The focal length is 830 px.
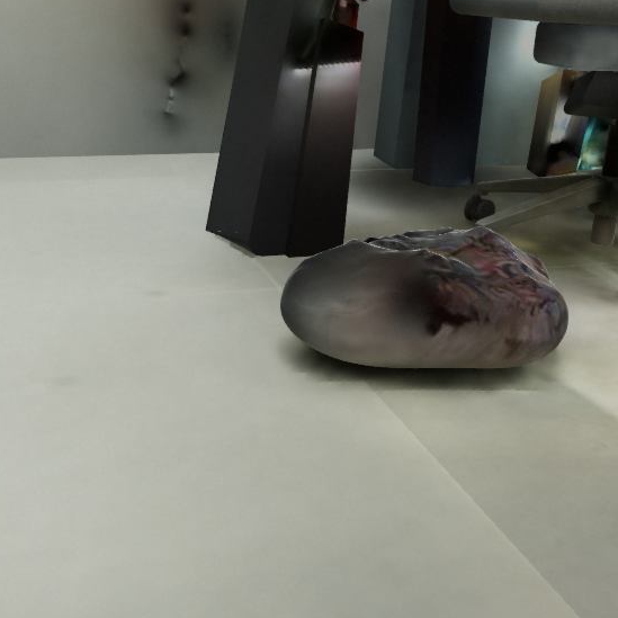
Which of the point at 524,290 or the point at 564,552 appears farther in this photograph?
the point at 524,290

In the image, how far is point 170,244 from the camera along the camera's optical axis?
1.777 metres

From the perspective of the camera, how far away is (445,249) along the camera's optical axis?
126.5cm

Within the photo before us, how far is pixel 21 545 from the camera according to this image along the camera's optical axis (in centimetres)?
79.9

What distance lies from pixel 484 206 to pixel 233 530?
4.466 ft

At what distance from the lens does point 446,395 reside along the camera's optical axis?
114.7 centimetres

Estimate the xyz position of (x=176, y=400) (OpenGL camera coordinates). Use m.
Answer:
(-0.178, -0.122, -1.102)

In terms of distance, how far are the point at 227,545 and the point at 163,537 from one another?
6.6 cm

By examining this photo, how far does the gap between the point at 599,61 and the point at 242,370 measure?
0.893m

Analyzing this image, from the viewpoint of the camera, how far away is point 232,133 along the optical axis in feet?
5.882

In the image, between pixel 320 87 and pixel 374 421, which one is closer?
pixel 374 421

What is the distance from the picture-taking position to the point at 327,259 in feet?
3.950

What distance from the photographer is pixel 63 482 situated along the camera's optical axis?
906 millimetres

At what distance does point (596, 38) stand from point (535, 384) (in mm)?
704

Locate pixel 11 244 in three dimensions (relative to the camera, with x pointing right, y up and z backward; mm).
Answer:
(-625, 135, -1733)

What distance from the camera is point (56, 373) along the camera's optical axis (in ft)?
3.824

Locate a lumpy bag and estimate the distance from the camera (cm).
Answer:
(392,312), 111.8 cm

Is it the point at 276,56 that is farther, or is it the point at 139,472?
the point at 276,56
